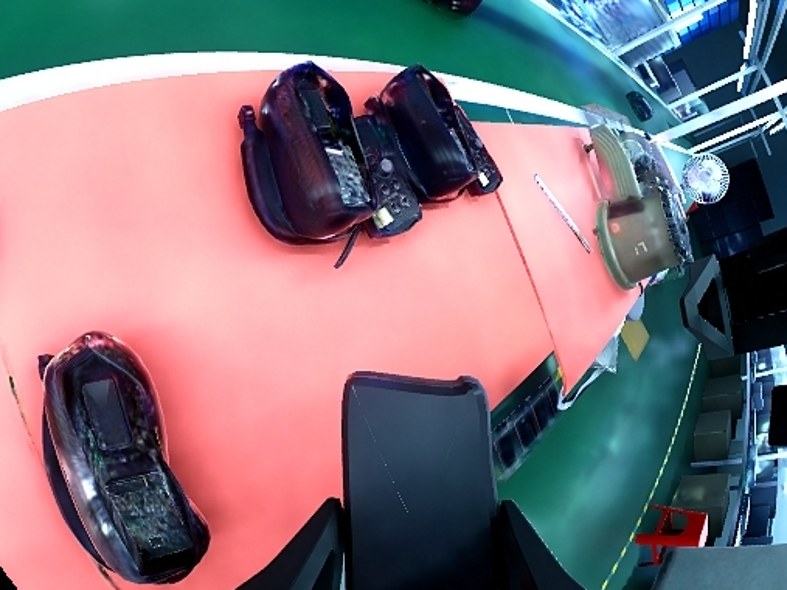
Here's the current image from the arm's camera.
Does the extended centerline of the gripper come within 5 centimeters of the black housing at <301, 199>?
no
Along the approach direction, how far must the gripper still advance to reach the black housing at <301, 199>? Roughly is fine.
roughly 12 centimeters
